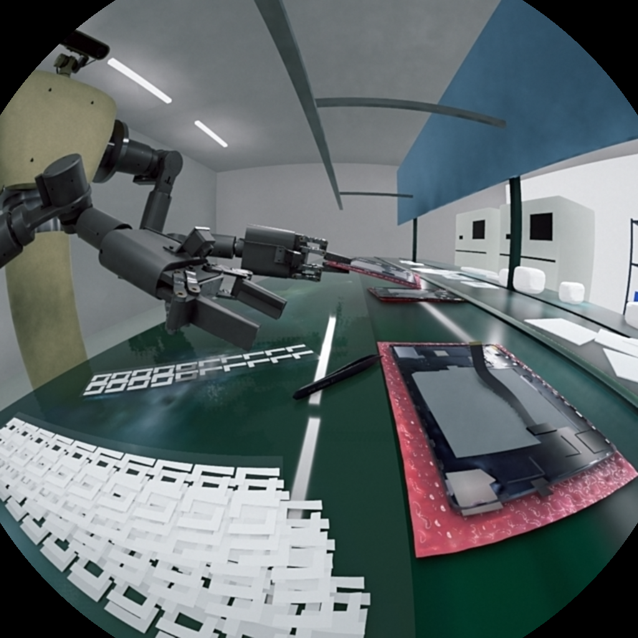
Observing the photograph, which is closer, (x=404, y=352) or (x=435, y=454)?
(x=435, y=454)

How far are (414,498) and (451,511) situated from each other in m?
0.024

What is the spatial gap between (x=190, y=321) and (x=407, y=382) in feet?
0.662

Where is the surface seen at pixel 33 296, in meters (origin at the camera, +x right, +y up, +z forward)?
(-0.489, 0.039, 0.252)

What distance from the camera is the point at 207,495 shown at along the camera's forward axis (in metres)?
0.109

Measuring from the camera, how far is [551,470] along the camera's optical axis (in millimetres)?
102

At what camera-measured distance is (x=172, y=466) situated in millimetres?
125

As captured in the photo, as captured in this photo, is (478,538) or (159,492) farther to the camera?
(159,492)

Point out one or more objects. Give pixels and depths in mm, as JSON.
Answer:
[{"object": "white perforated strips", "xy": [221, 490], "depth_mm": 114}, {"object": "black tweezers", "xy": [372, 360], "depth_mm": 275}]

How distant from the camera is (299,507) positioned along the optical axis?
0.358 ft

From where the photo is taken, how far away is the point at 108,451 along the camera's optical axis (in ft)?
0.400

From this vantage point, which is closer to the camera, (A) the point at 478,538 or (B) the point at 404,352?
(A) the point at 478,538

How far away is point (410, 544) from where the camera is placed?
0.089 metres

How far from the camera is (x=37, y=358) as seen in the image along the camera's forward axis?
26.7 cm

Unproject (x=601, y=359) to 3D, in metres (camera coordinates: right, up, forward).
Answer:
(0.460, -0.065, 0.240)

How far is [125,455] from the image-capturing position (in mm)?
123

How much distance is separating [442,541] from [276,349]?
26.9cm

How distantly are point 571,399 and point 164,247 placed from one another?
461mm
